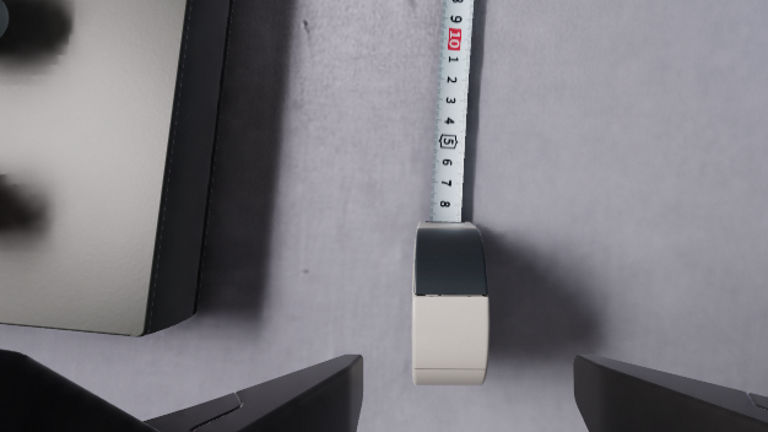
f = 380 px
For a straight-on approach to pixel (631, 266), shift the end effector 9 centimeters to the right and 1 centimeter up.
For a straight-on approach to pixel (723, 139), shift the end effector 13 centimeters to the right and 7 centimeters up.
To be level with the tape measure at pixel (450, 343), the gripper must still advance 4 centimeters.
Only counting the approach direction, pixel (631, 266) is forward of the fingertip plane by 9 centimeters.
